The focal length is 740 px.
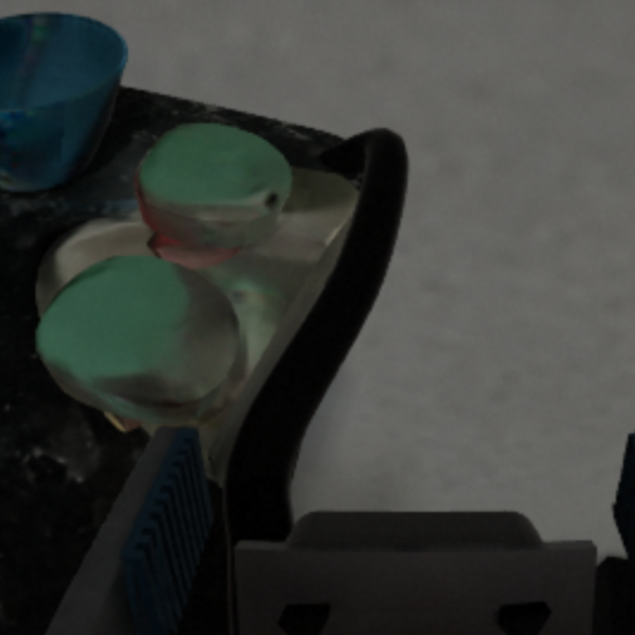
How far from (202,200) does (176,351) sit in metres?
0.07

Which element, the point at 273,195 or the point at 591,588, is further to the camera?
the point at 273,195

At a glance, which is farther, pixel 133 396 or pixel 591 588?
pixel 133 396

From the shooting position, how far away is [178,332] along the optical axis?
246mm

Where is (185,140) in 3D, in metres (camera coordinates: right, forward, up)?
(-0.058, 0.310, 0.076)

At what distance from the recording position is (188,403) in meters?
0.23

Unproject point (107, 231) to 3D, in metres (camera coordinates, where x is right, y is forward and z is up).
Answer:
(-0.096, 0.326, 0.040)

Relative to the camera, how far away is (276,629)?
0.172ft

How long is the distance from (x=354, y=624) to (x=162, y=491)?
0.09 metres

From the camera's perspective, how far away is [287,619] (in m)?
0.05

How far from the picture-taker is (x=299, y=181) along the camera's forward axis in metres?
0.40

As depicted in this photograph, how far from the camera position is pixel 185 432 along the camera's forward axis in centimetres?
14.9

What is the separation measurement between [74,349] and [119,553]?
133 mm

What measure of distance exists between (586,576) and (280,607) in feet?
0.08

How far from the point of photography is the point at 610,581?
2.631 feet

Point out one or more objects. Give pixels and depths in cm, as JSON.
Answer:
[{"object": "green cast", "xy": [124, 323], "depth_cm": 24.6}]

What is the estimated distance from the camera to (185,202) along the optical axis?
0.928 feet
